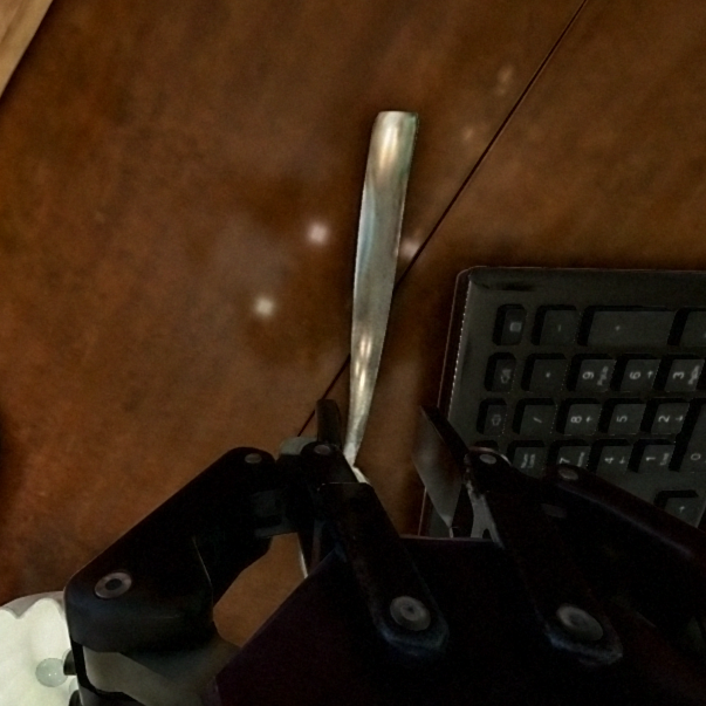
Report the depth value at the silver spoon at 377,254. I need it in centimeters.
The silver spoon at 377,254 sits about 18.6 cm away.
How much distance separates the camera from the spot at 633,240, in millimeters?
The depth is 206 mm.
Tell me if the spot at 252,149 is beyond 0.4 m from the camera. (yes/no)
No
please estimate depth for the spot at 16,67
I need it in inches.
Roughly 6.2 in.
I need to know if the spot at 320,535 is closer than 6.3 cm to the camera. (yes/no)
No
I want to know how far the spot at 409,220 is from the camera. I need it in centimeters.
Approximately 19.1 cm.
